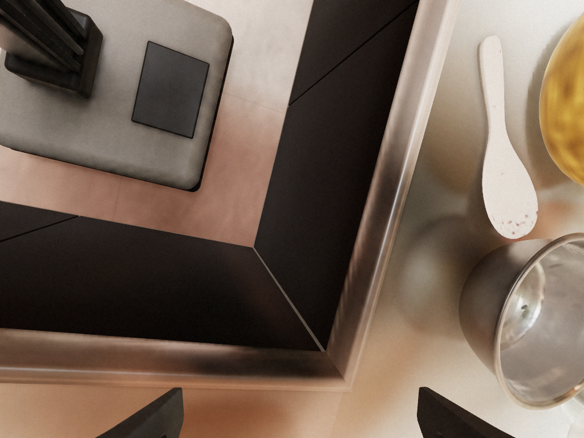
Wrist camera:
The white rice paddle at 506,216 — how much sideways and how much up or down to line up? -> Right 22.5cm; up 3.9cm.
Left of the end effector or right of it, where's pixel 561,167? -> Right.
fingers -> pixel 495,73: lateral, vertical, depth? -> Right 19.6cm; up 18.0cm; forward 20.5cm.
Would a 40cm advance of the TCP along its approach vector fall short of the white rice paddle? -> No.
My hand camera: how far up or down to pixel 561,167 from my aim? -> Up 9.0cm.
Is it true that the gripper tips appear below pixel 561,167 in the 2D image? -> Yes.
